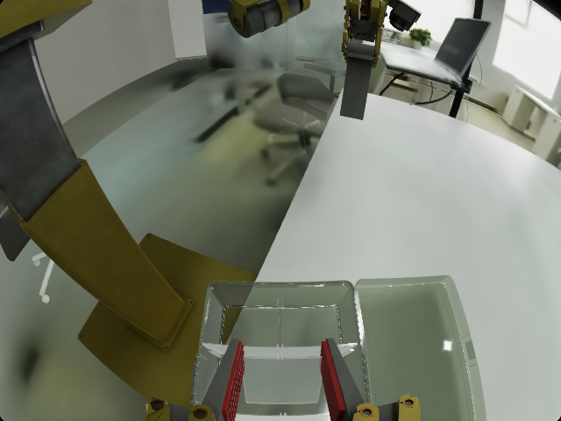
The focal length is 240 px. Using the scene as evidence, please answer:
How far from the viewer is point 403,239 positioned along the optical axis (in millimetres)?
269

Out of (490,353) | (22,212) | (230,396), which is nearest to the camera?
(230,396)

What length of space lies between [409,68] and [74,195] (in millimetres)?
875

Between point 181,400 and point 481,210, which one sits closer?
point 481,210

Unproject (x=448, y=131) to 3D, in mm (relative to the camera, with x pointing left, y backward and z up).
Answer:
(-438, -496, 207)

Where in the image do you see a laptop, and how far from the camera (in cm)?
[467, 39], 47.8 cm

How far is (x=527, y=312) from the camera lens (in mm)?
174

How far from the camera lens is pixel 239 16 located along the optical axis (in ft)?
1.008

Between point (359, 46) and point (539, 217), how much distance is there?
1.683ft

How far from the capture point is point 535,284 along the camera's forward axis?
19.8cm

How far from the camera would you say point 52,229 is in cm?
22.4

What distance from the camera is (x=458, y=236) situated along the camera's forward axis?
0.879 ft

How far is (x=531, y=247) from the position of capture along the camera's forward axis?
9.53 inches

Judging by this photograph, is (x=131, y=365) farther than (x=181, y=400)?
Yes

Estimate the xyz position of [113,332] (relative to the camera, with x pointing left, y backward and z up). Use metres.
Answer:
(0.526, -0.558, -0.385)

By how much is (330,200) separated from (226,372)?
9.92 inches

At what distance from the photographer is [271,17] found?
12.70 inches

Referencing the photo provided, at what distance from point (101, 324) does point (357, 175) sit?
853 millimetres
